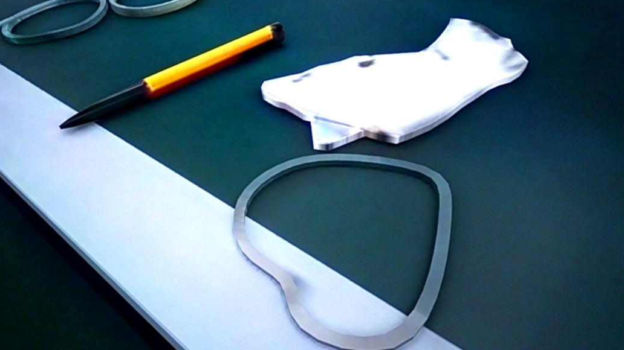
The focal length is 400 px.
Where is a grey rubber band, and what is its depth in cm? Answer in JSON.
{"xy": [288, 285], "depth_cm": 12.9}
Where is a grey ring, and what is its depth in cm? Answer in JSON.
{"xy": [178, 3], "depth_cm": 30.5}
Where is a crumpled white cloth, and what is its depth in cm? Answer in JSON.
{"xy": [407, 110], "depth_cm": 18.1}
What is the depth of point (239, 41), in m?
0.23
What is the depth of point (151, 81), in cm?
21.5
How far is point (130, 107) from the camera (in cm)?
21.7
